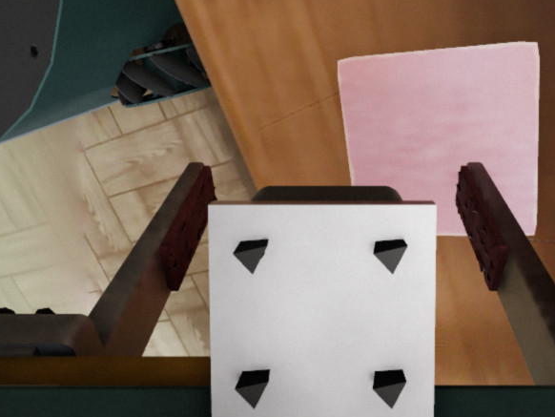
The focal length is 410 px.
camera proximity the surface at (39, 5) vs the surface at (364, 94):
The surface at (364, 94)
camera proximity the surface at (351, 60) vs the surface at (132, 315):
The surface at (132, 315)
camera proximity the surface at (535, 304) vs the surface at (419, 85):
The surface at (535, 304)
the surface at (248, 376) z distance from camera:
55 millimeters
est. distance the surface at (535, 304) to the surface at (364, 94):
125 millimeters
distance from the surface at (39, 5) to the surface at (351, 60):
327 millimeters
